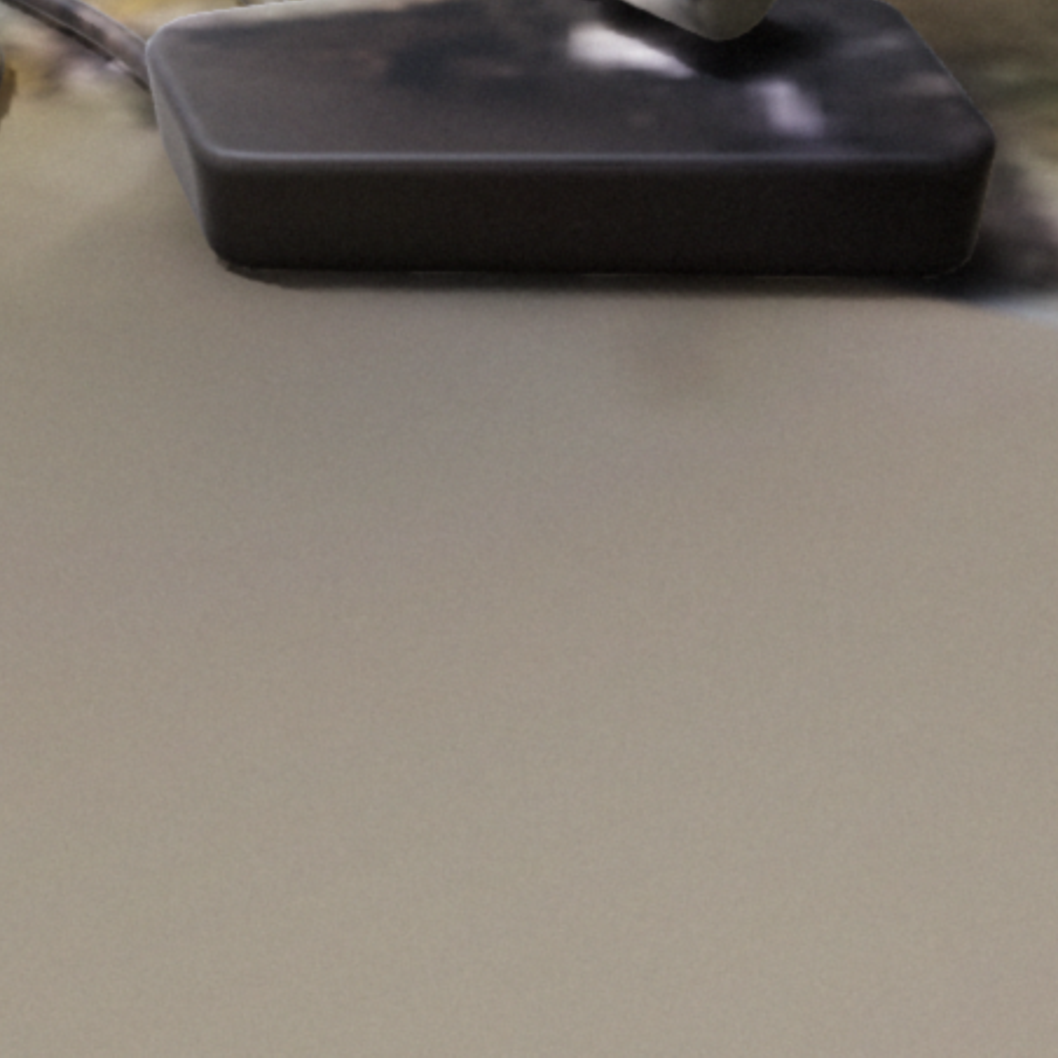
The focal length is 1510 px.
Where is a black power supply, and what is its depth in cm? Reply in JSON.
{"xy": [686, 104], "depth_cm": 26.4}
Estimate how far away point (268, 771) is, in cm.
19.1
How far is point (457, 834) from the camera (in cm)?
18.3
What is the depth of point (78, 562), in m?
0.222
